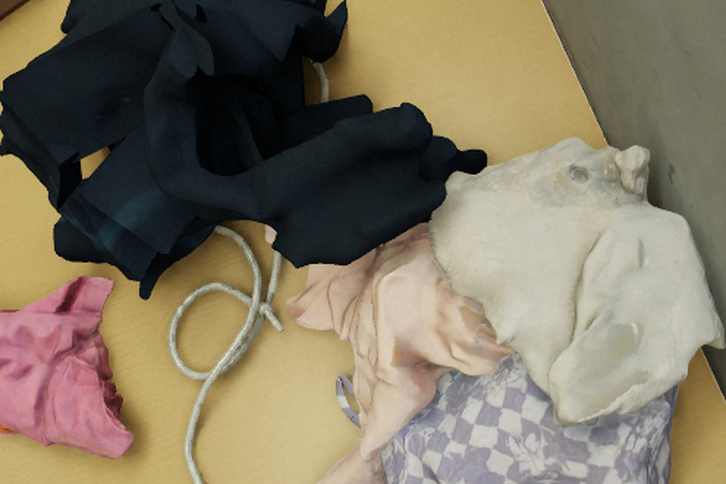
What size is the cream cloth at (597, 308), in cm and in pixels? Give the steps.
Physical size ≈ 19.0 cm
Edge pixels: (515, 157), (649, 403)
Apparent size = √((649 − 515)² + (403 − 157)²) = 280 px
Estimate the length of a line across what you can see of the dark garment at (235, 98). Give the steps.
Physical size ≈ 34.4 cm
Edge pixels: (55, 253), (346, 4)
Apparent size = √((346 − 55)² + (253 − 4)²) = 383 px
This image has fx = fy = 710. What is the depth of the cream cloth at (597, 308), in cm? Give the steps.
Distance from the camera = focal length × physical size ÷ apparent size = 710 × 19.0 ÷ 280 = 48.2 cm
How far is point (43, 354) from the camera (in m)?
0.608
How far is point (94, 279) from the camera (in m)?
0.640
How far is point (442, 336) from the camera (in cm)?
48.2
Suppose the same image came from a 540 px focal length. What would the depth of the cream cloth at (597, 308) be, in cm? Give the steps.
Distance from the camera = focal length × physical size ÷ apparent size = 540 × 19.0 ÷ 280 = 36.6 cm
